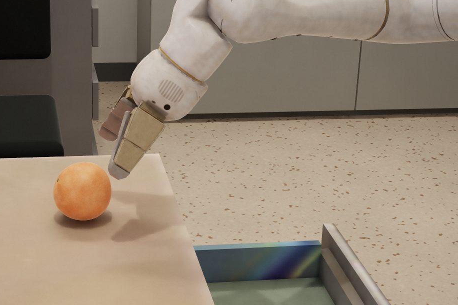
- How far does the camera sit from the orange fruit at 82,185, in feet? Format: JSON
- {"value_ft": 4.3}
